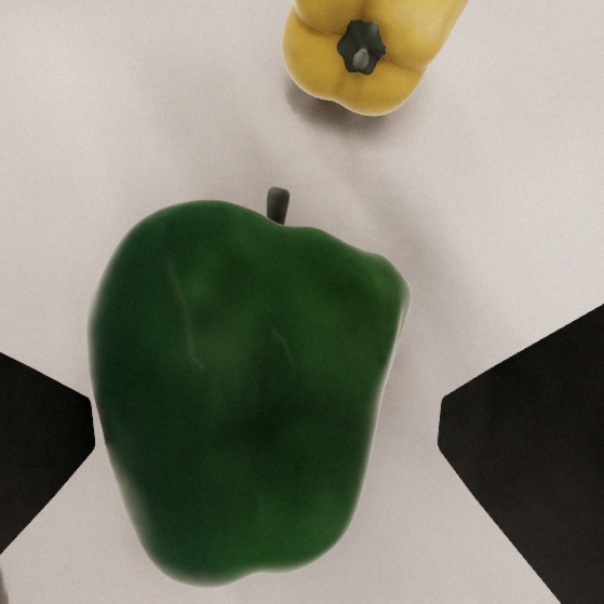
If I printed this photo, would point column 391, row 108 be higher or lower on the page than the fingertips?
higher
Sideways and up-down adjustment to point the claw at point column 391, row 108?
right 5.1 cm, up 9.2 cm
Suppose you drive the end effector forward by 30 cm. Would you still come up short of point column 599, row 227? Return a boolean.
false
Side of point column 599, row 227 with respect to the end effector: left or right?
right
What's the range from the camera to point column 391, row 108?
14.4 cm
